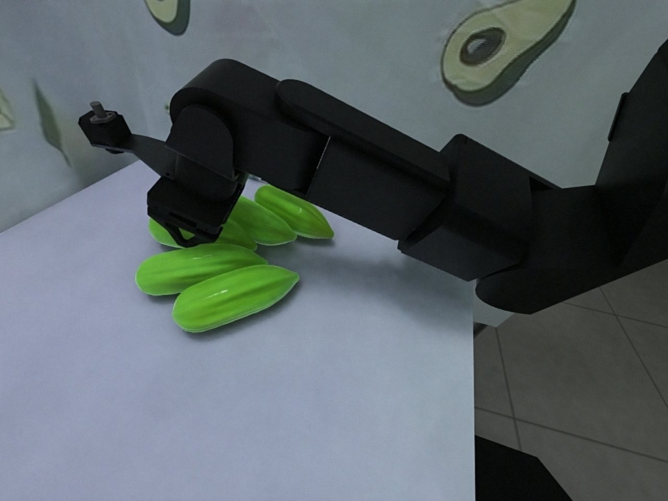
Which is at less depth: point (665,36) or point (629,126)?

point (629,126)

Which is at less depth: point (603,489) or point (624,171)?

point (624,171)

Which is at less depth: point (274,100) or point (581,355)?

point (274,100)

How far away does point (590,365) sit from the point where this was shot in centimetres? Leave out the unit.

109.6

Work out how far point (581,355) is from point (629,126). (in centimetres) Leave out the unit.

137.2

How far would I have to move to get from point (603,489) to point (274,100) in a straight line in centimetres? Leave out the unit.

135.5

